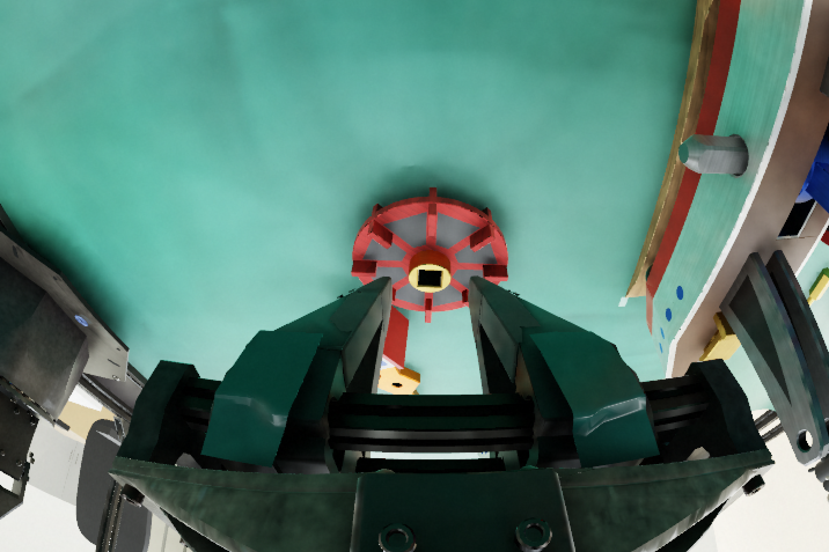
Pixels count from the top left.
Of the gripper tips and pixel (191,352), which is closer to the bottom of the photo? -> Pixel (191,352)
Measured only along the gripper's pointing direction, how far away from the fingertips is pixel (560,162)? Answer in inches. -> About 0.5 inches
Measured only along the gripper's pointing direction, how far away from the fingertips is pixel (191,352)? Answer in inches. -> About 2.1 inches
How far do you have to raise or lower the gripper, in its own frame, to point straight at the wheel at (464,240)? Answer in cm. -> Up 1.4 centimeters
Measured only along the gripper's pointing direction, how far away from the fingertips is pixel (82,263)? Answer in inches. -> About 1.1 inches
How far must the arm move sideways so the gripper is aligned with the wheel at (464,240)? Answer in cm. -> Right 1.4 centimeters
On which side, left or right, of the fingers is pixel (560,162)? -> Right
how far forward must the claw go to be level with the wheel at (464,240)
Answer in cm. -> About 0.8 centimeters
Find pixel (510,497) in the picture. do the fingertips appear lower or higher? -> Higher
